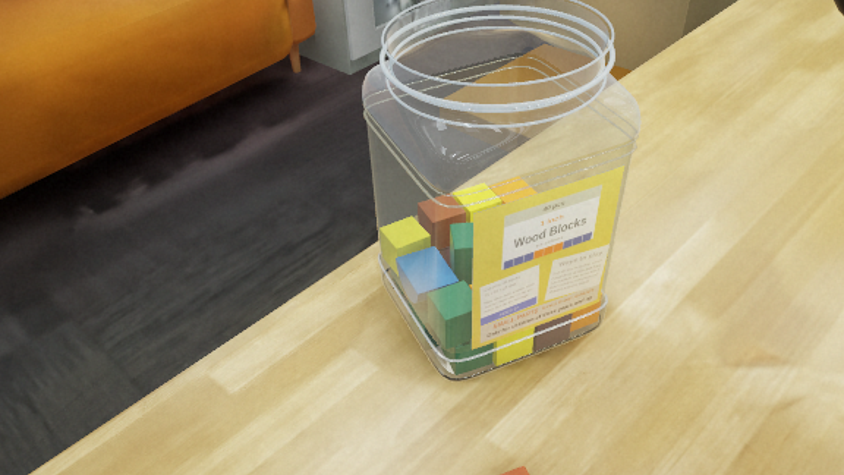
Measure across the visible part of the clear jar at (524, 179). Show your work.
Real span ≈ 15.0 cm
Opposite edges: (373, 195), (629, 169)
Span in the image = √((629 − 373)² + (195 − 169)²) = 257 px
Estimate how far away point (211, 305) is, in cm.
158.3
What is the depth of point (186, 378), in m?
0.451
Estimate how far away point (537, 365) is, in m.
0.439
